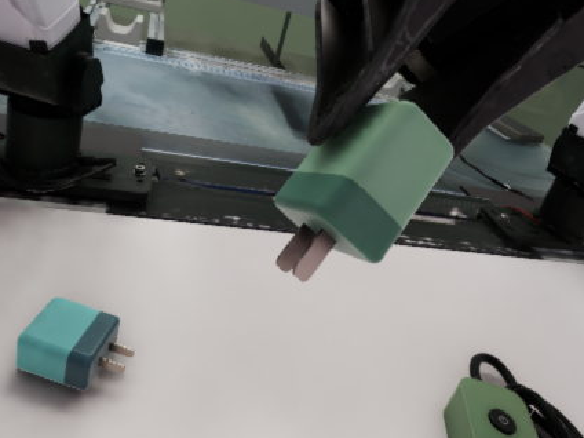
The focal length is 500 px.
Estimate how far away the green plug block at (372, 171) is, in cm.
14.6
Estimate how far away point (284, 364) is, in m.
0.35
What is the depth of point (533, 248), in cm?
62.1
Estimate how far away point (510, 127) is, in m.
1.04
